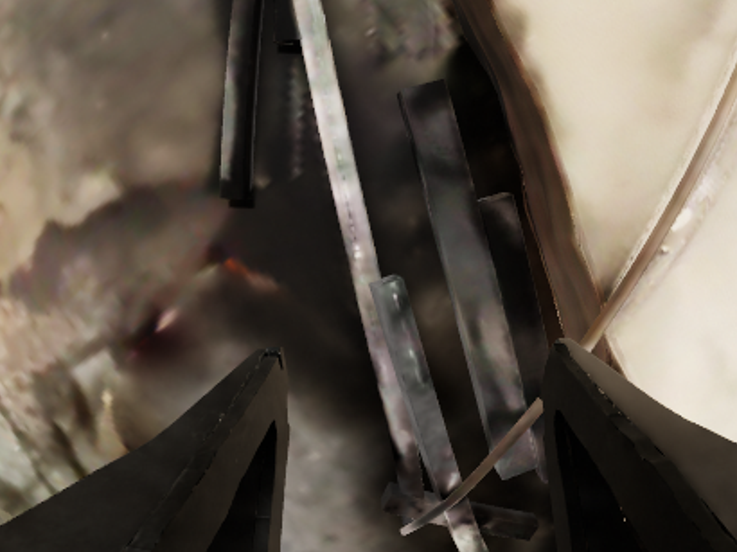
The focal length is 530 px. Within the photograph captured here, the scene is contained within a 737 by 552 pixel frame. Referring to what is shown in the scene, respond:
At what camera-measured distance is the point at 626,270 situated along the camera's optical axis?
0.173 meters

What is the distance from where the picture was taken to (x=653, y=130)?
0.163 metres

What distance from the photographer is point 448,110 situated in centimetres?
27.6

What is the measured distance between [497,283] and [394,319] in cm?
6.2

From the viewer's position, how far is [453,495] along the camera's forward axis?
0.246 m

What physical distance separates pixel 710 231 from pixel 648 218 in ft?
0.101

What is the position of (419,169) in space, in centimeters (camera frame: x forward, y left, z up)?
(29.4, -2.9, 6.0)

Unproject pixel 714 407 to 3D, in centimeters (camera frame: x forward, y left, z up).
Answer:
(18.9, -14.4, -6.2)

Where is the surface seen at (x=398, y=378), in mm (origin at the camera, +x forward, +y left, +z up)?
(312, -17, -61)

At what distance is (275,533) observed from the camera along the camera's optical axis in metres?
0.088

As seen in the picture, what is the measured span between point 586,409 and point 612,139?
12.2 cm

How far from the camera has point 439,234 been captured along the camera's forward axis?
294 mm

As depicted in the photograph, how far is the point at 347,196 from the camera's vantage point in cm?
29.1

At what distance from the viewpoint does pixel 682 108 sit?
0.162 meters

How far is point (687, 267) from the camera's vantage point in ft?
0.571

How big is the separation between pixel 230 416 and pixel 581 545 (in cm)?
6.1

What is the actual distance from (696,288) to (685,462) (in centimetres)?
15.4

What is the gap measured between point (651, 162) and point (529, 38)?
6.2cm
